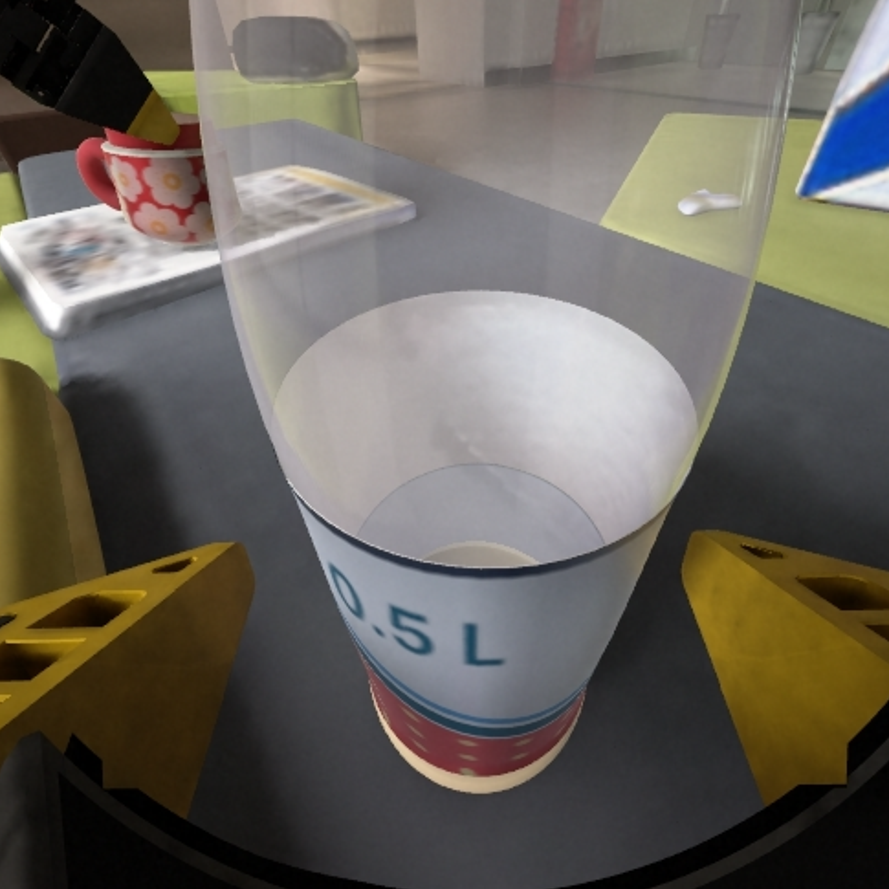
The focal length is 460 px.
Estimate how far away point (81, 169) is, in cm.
39.2
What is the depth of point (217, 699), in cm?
8.8
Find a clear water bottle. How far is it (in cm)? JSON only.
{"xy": [490, 206], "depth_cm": 3.0}
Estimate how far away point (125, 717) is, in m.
0.065
